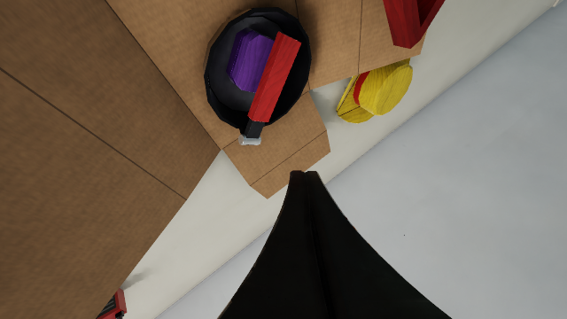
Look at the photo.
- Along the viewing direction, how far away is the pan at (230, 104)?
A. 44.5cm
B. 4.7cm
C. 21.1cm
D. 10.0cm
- C
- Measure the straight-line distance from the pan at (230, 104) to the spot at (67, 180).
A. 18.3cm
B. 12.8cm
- B
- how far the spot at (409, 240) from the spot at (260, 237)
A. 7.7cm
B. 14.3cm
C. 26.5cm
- C
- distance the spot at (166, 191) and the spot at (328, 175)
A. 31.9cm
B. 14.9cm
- A
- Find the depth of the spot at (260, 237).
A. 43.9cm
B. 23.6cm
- A
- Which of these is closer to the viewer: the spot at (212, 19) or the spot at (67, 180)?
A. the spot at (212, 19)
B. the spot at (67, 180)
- B
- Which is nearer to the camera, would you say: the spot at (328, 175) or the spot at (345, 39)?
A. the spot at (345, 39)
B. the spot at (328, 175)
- A
